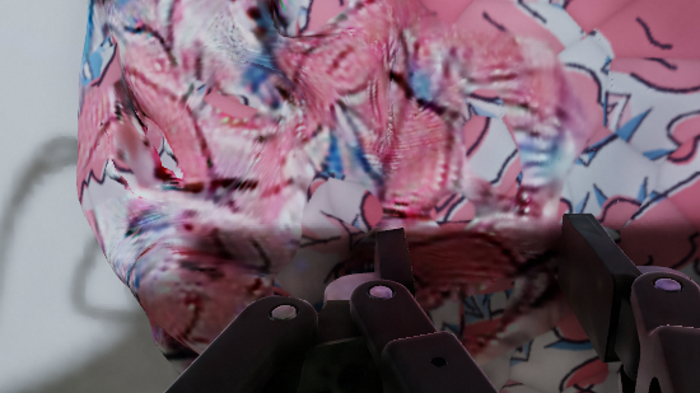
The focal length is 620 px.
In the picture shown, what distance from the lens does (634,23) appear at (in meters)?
0.145

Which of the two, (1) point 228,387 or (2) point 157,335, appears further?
(2) point 157,335

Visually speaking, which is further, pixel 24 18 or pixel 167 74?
pixel 24 18

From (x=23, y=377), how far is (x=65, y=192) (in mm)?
87

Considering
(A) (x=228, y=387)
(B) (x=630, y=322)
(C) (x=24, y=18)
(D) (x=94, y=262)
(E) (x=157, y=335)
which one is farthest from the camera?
(D) (x=94, y=262)

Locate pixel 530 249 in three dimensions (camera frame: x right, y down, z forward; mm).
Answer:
(48, 14, 166)

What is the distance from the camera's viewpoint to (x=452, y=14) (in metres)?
0.137

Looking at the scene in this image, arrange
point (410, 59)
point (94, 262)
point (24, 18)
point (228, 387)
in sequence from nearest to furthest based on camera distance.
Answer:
point (228, 387), point (410, 59), point (24, 18), point (94, 262)

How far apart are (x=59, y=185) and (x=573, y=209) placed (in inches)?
6.96

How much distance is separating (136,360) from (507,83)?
0.618ft

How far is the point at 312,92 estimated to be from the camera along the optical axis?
0.158m

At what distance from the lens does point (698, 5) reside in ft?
0.472

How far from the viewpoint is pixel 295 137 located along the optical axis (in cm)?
15.9

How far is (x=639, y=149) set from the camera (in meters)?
0.159

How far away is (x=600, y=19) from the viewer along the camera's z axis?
0.471ft

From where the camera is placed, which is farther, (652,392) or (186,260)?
(186,260)

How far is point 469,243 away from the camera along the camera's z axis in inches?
6.35

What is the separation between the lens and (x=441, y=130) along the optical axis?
0.154 meters

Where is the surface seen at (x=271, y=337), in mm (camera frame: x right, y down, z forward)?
(-14, 24, 108)

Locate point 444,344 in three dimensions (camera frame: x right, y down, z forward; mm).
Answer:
(15, 23, 96)

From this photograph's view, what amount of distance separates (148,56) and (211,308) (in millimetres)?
66

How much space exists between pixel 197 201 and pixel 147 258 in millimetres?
19

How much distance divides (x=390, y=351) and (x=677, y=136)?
105mm
